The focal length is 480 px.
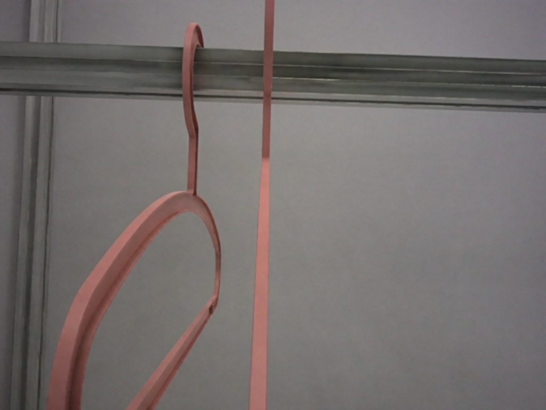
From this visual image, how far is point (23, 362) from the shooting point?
0.629 metres

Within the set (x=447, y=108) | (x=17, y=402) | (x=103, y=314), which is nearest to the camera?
(x=103, y=314)

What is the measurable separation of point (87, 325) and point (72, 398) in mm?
21

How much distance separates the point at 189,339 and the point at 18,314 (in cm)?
37.8

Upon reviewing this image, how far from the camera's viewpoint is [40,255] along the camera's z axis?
24.79 inches

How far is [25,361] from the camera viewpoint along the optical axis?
63.0 cm

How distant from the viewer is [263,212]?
210 mm

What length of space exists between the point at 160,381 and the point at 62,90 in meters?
0.220

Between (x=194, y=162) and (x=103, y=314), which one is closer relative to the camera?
(x=103, y=314)

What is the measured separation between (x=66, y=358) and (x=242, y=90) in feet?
0.771

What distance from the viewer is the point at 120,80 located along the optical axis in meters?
0.330

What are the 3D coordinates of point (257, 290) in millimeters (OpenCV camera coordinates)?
(-5, 29, 163)

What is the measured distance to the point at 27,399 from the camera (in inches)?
24.39

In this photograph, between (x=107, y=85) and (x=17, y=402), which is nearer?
(x=107, y=85)

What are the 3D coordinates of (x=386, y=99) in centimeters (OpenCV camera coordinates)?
(7.9, -7.4, 33.8)

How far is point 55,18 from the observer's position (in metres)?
0.655

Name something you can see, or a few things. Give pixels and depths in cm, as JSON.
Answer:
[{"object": "pink hanger", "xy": [106, 286], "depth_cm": 16.9}, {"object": "metal hanging rail", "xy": [305, 79], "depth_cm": 33.2}]

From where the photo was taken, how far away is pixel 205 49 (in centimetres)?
33.2
